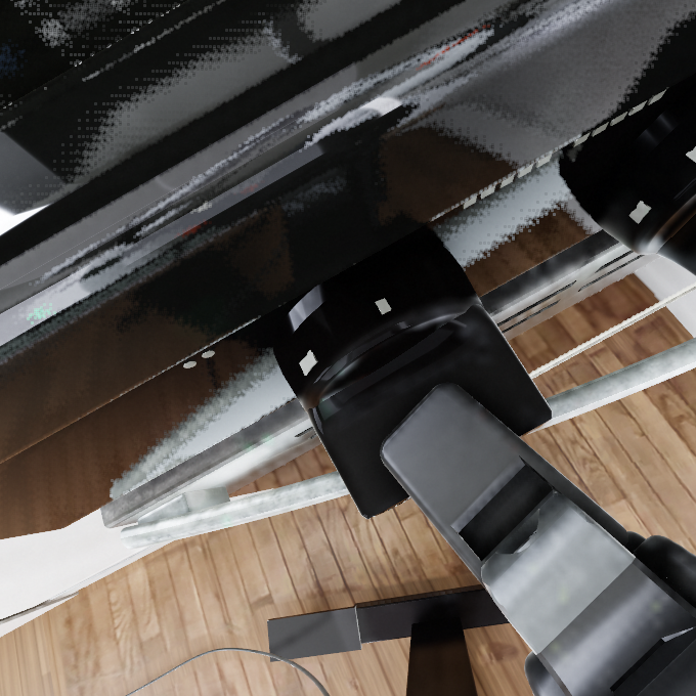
The point at (x=269, y=474) and the point at (x=111, y=688): which is further from the camera? -> point at (x=111, y=688)
How much distance lies between the point at (x=425, y=201) and the point at (x=142, y=575), point to point (cm)? Number only. -> 118.3
The point at (x=142, y=575) — depth (cm)? Number only. -> 92.9
Is the point at (x=375, y=469) set back farther from the camera than the point at (x=425, y=201)? Return a boolean. -> true
What's the as-the-crow-flies distance from the point at (x=244, y=457) to the point at (x=498, y=109) (cm)? Number only. -> 14.3
Say which is nearer to the lens: the point at (x=244, y=457) or the point at (x=498, y=109). -> point at (x=498, y=109)
Any idea how far the point at (x=111, y=688) is from the point at (x=269, y=474) (cm)? Number only. -> 108.8
